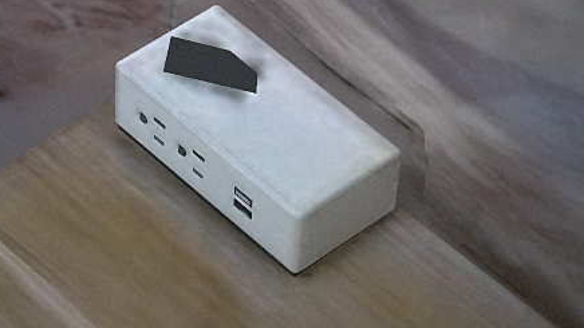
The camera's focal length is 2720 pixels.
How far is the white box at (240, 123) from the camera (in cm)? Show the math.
True size ≈ 14.7 cm
Endpoints: (148, 44), (364, 228)
Size in the image = √((364 - 148)² + (228 - 44)²) = 284 px
Distance = focal length · true size / size in the image = 2720 · 14.7 / 284 = 140.8 cm
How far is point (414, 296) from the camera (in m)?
1.34
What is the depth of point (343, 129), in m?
1.35
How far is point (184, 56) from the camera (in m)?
1.39
